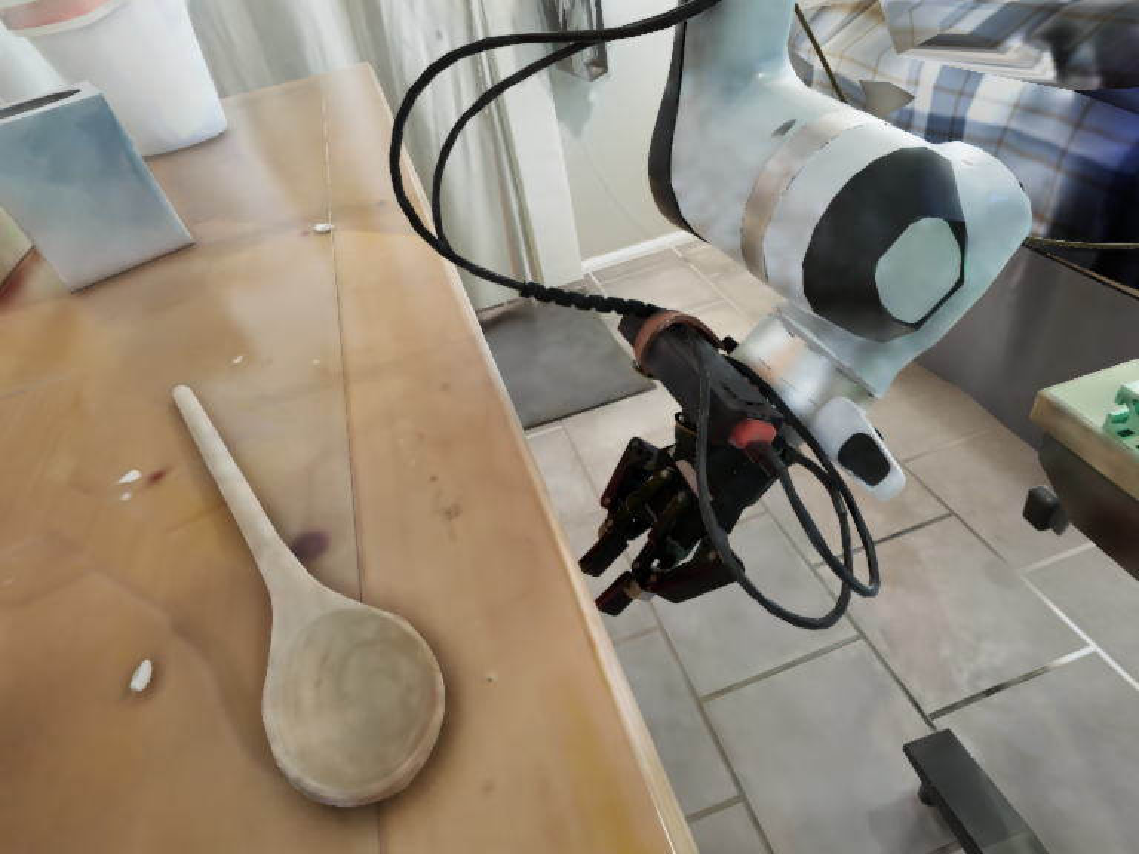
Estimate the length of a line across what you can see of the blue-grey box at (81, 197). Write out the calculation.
Real size ≈ 17.4 cm
Edge pixels: (20, 99), (127, 271)
Size in the image = √((127 − 20)² + (271 − 99)²) = 203 px
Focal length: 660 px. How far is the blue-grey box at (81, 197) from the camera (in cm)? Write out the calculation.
Depth = focal length × real size ÷ size in the image = 660 × 17.4 ÷ 203 = 56.6 cm
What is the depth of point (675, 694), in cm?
110.9
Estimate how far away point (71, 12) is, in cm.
74.3
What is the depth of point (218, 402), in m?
0.39
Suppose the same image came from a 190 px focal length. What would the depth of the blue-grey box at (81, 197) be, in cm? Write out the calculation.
Depth = focal length × real size ÷ size in the image = 190 × 17.4 ÷ 203 = 16.3 cm
